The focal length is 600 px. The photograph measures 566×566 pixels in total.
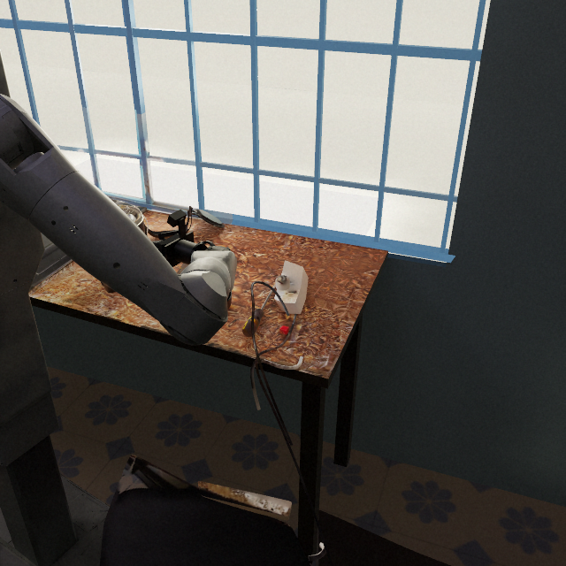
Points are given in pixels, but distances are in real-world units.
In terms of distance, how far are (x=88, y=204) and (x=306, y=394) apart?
0.828 m

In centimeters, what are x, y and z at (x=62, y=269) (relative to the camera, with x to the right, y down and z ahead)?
(-62.6, -3.9, 169.5)

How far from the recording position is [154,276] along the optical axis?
945 mm

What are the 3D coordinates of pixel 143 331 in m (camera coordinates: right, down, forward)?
(-0.343, 0.119, 1.472)

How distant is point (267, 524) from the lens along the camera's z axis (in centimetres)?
139.7

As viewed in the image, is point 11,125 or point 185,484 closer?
point 11,125

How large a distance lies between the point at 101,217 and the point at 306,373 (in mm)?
601

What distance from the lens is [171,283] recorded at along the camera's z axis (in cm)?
95.5

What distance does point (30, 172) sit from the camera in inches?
35.46

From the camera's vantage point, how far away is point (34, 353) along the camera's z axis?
131.2cm

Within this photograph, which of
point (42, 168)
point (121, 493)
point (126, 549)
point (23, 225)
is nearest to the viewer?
point (42, 168)

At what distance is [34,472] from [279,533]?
614mm

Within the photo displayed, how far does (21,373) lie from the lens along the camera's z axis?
129.7 centimetres

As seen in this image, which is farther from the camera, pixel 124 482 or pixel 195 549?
pixel 124 482

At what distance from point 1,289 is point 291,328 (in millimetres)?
636

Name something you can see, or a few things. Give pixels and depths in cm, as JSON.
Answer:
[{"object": "white elongated block", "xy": [288, 286], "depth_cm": 156.9}]

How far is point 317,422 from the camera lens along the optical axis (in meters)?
1.578

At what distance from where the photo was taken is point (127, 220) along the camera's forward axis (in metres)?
0.956
